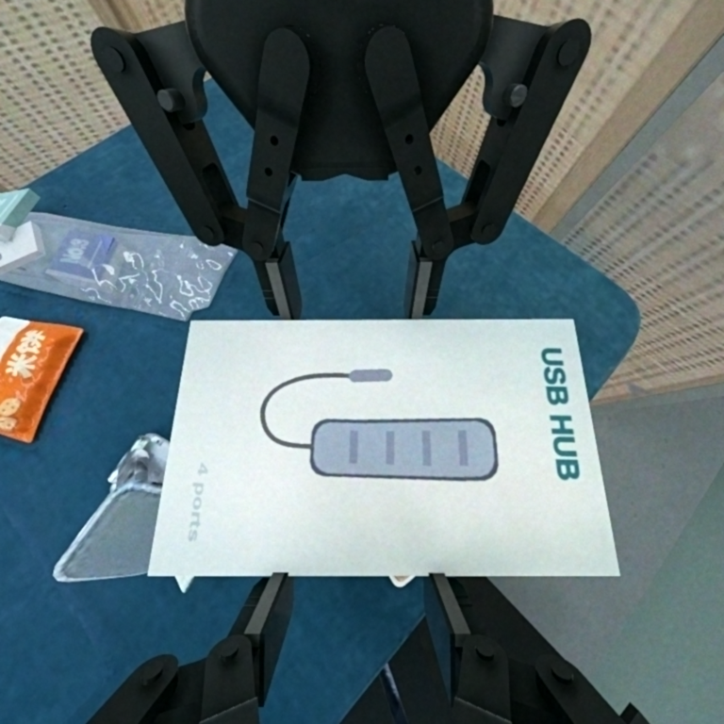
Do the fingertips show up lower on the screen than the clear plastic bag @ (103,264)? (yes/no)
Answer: yes
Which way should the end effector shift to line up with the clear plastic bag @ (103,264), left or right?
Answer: left
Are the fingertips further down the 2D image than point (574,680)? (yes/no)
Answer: no
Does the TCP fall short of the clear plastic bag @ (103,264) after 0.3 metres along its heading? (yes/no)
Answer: no
